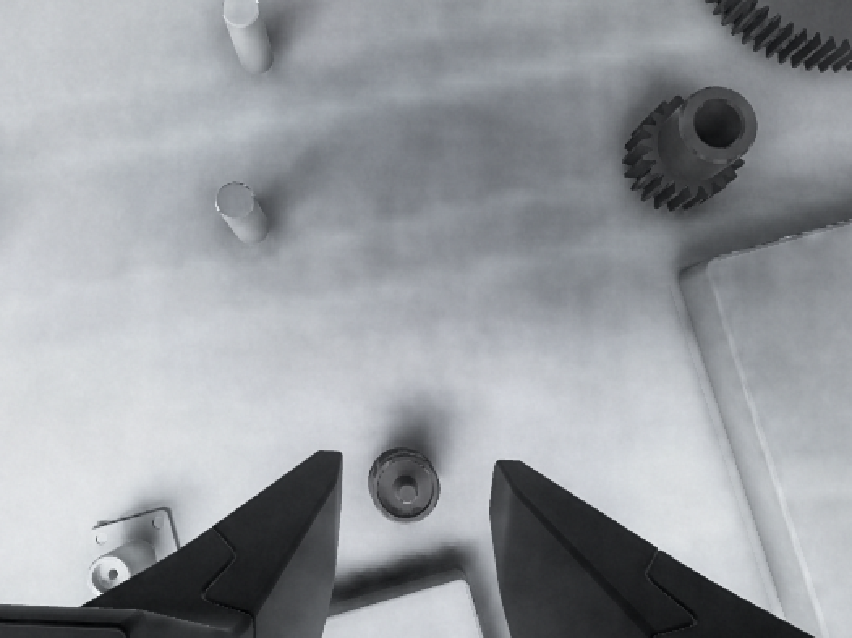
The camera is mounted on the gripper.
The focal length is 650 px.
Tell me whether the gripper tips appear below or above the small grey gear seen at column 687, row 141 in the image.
The gripper tips appear below the small grey gear seen at column 687, row 141 in the image.
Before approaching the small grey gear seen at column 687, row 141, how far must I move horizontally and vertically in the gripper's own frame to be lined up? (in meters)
Move 0.05 meters right and 0.05 meters up.
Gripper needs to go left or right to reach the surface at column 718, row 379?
Hmm, right.
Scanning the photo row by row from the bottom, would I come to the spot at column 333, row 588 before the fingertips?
Yes.
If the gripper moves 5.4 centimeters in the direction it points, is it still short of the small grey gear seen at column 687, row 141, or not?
no
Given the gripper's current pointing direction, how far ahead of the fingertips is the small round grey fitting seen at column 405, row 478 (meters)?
Approx. 0.02 meters.
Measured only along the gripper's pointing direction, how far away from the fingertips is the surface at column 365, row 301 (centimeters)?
5 centimeters in the pointing direction.
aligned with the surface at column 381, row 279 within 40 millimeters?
yes
